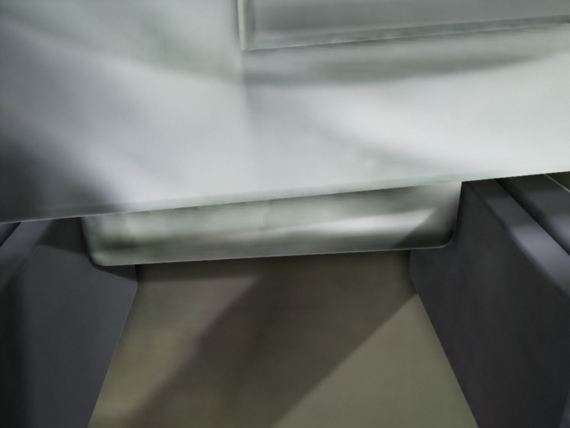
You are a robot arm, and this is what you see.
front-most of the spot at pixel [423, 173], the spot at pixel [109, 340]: The spot at pixel [423, 173]
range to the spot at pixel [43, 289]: 4.7 centimeters
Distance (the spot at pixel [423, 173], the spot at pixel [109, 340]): 4.4 centimeters
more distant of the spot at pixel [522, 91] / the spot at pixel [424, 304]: The spot at pixel [424, 304]
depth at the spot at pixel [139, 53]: 3.1 centimeters
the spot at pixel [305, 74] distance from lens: 3.4 centimeters
